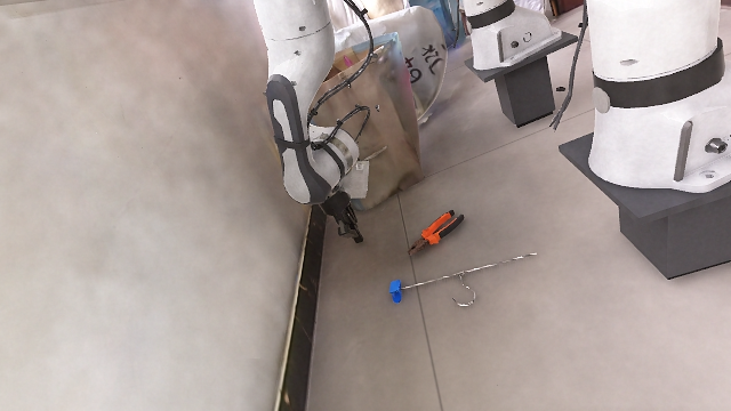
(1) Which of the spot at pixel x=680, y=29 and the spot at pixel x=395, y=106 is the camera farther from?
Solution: The spot at pixel x=395, y=106
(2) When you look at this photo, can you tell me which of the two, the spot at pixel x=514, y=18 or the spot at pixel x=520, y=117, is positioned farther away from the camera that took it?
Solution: The spot at pixel x=520, y=117
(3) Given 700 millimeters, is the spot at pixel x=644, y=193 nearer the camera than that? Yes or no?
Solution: Yes
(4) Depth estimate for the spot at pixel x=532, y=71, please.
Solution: About 955 millimeters
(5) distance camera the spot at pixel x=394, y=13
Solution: About 1168 millimeters
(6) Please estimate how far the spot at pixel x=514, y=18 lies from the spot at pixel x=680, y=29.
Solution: About 618 millimeters
